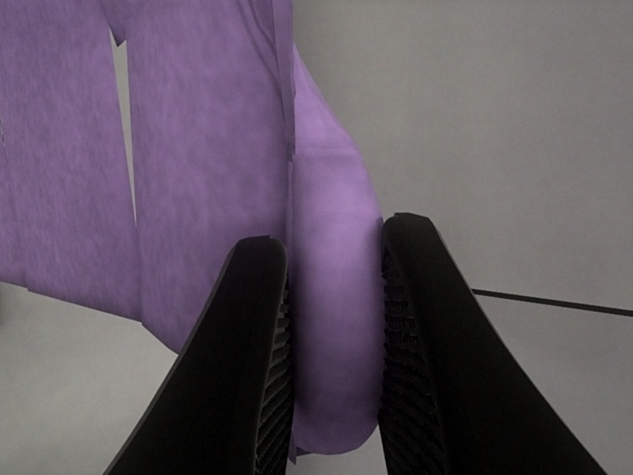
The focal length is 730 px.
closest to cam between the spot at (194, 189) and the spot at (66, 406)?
The spot at (194, 189), I think.
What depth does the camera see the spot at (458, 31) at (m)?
That's 0.464 metres.
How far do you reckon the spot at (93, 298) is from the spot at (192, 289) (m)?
Approximately 0.058 metres.
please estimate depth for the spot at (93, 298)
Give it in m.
0.189 metres or so.
